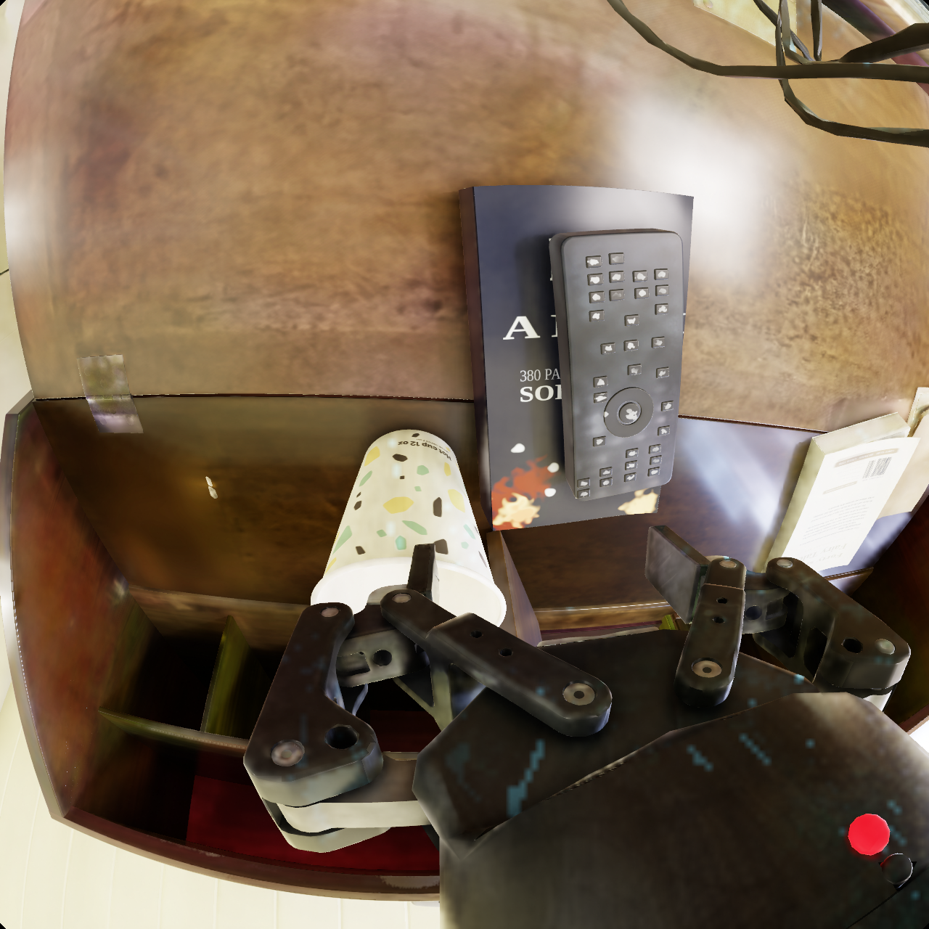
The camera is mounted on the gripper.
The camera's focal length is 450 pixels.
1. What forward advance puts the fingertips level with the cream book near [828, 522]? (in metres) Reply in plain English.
Projected onto the approach axis, the distance from the fingertips to the cream book near [828, 522] comes to 0.145 metres.
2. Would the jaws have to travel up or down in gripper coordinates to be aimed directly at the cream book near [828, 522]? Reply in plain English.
In the gripper frame, the vertical direction toward the cream book near [828, 522] is down.
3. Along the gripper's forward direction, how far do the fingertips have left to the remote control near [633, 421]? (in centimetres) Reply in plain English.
Along where the gripper points, the separation between its tips and the remote control near [633, 421] is 4.8 centimetres.
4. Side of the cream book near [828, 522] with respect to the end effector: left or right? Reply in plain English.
The lateral correction needed for the cream book near [828, 522] is to the right.
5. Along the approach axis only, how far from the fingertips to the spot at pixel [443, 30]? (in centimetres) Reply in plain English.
Measured along the approach axis, the fingertips are short of the spot at pixel [443, 30] by 3.4 centimetres.
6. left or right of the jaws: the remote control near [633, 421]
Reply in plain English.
In this image, the remote control near [633, 421] sits on the gripper's right.
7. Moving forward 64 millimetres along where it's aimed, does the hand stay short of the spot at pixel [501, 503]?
Yep
